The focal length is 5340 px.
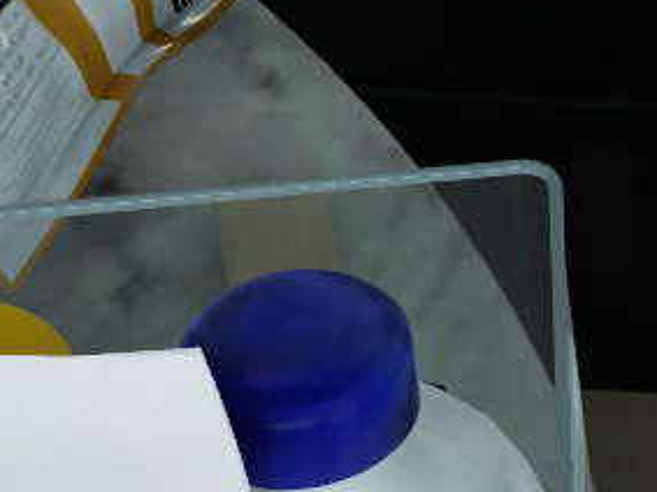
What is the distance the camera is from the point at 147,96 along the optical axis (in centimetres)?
125.5

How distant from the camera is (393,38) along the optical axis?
207.4cm

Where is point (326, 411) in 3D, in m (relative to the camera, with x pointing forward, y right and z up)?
(0.866, 0.000, -0.027)

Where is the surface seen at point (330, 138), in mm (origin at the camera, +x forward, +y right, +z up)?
(1234, 1, 25)

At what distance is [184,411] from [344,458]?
1.62 inches

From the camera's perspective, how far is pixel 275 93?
4.098 ft

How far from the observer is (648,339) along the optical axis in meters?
2.104

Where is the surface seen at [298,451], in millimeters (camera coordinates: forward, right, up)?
(870, -5, -33)

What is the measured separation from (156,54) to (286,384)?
1.118 ft

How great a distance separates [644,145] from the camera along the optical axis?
2039 millimetres

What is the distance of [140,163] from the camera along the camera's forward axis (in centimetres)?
123.6

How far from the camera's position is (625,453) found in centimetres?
224.6

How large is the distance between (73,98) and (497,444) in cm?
30.4

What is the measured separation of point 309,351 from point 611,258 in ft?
3.975

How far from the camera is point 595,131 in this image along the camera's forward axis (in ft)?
6.693

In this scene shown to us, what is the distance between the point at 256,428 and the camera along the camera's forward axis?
86.7 centimetres

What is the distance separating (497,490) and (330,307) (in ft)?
0.139
